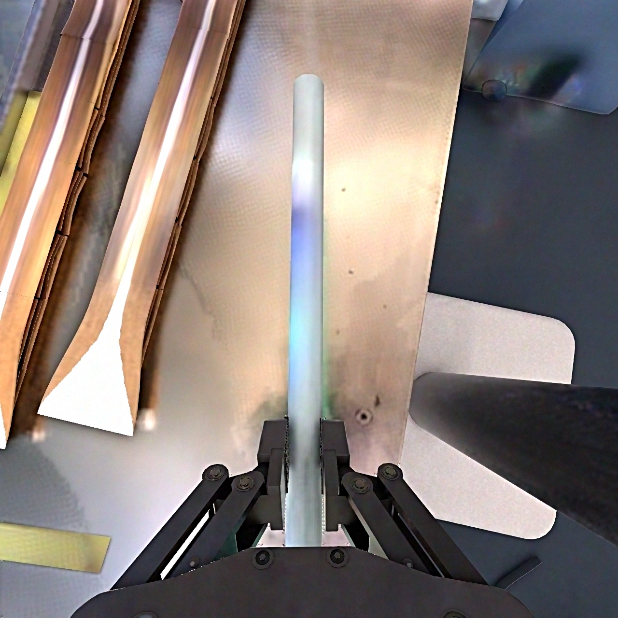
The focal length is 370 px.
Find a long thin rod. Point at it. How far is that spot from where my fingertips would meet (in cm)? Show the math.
Where the fingertips would meet: pixel (304, 427), depth ≈ 13.8 cm
Long thin rod: pixel (310, 229), depth ≈ 14.0 cm
Ahead = object depth - fingertip depth = 14.0 - 13.8 = 0.2 cm
Right of the fingertips ≈ 0.2 cm
Down from the fingertips ≈ -7.5 cm
Total distance = sqrt(ahead^2 + right^2 + down^2) = sqrt(0.2^2 + 0.2^2 + (-7.5)^2) = 7.5 cm
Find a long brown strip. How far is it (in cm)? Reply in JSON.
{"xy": [136, 241], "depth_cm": 20.3}
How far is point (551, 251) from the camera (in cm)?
110.2
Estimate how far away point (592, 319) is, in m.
1.073
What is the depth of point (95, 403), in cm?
19.2
